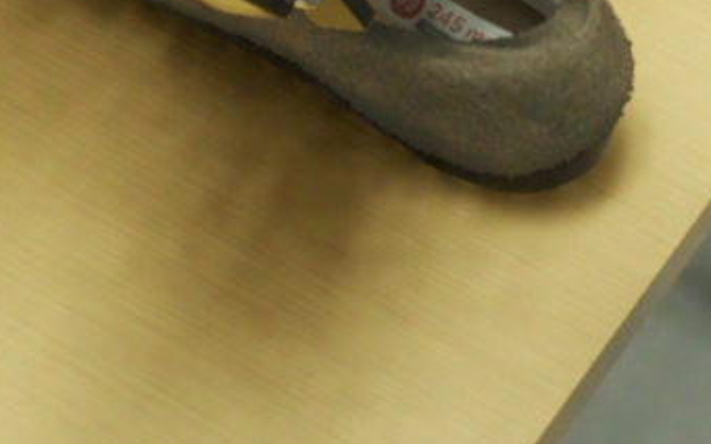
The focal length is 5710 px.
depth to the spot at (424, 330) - 6.6 feet
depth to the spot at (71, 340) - 6.6 feet
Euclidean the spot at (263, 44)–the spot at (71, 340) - 0.4 feet
